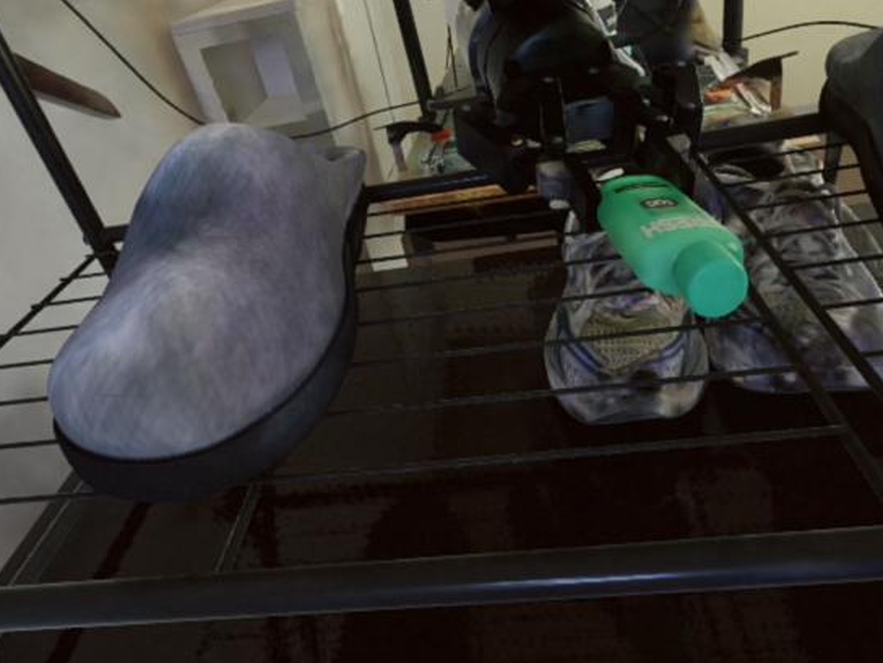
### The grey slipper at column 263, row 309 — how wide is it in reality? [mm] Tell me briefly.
Something like 103 mm.

